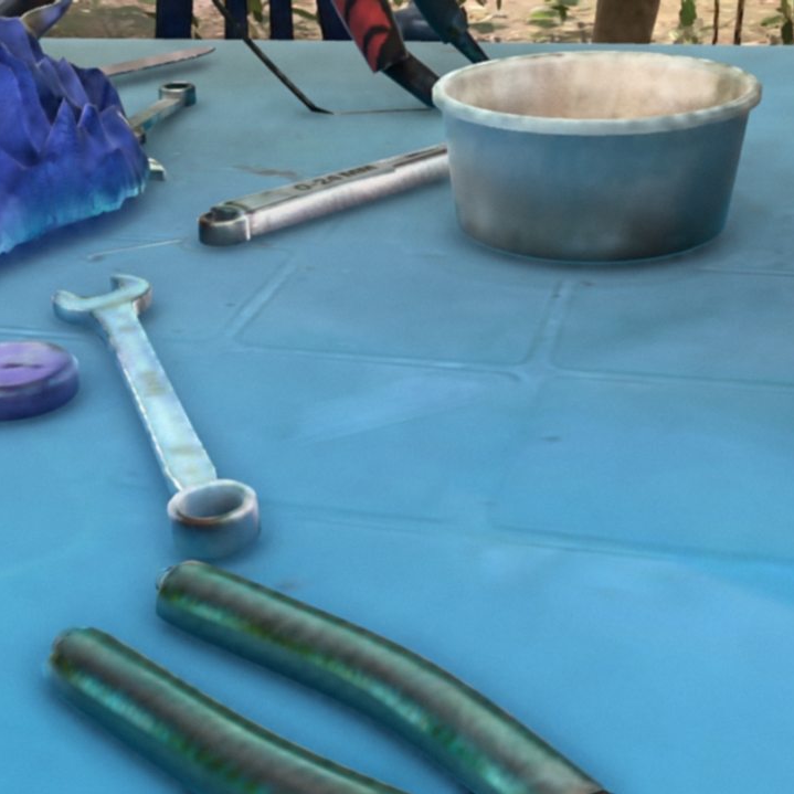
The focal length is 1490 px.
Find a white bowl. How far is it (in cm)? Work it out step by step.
Pixel: (648, 155)
Opposite edges: (448, 157), (739, 157)
Apparent size = 739 - 448 = 291 px
Physical size: about 9.6 cm
Distance from the camera = focal length * physical size / apparent size = 1490 * 9.6 / 291 = 49.2 cm
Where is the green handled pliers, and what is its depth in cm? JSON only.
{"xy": [476, 741], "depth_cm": 25.2}
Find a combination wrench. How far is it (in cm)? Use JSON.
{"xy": [194, 508], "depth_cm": 34.2}
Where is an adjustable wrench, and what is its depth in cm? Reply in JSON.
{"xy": [360, 182], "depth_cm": 56.5}
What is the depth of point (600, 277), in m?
0.484
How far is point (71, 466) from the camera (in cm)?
37.7
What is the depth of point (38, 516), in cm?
35.4
